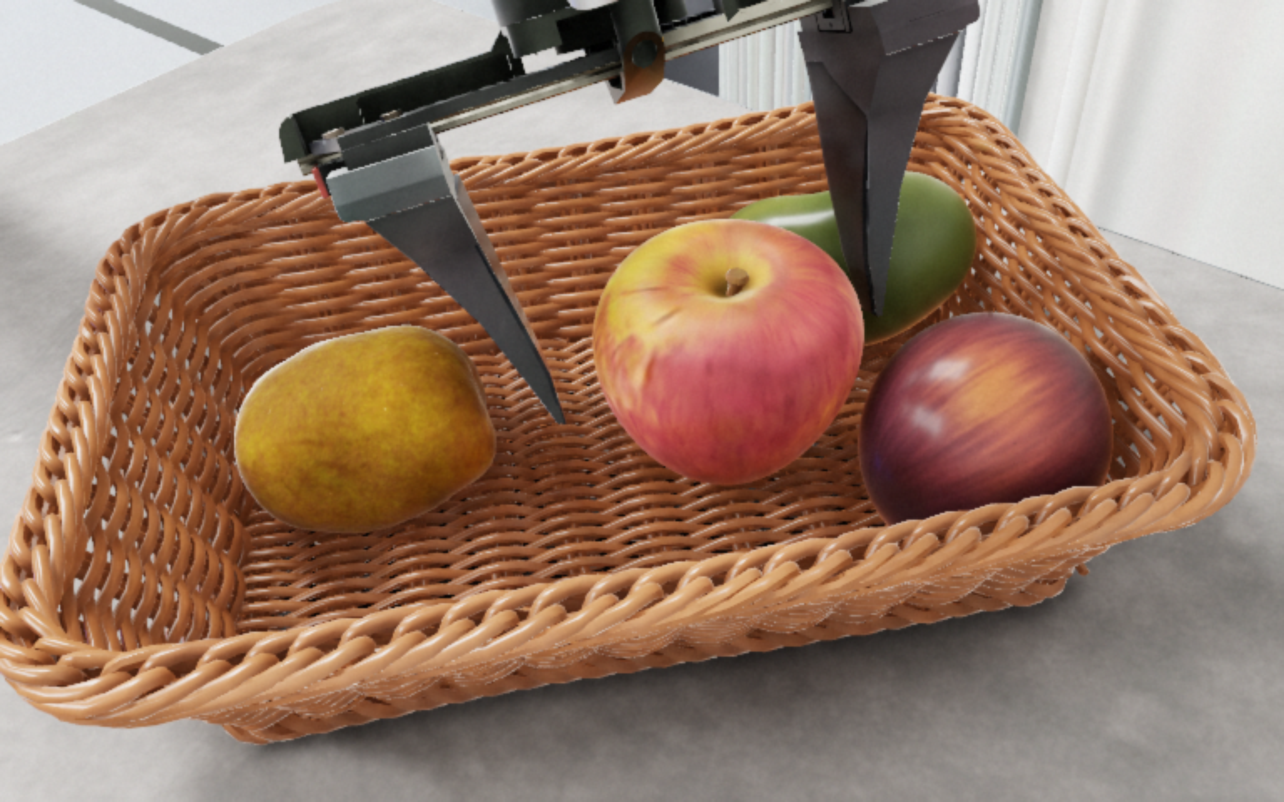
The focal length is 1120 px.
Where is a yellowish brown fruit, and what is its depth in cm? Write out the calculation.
Position in the image: (388, 405)
Endpoints: (237, 462), (486, 402)
Size in the image = sqrt((486 - 237)**2 + (462 - 402)**2) = 256 px
Physical size ~ 6.8 cm
Depth = focal length * physical size / size in the image = 1120 * 6.8 / 256 = 29.8 cm
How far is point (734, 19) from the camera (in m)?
0.280
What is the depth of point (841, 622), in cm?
29.8
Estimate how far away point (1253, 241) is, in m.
0.983
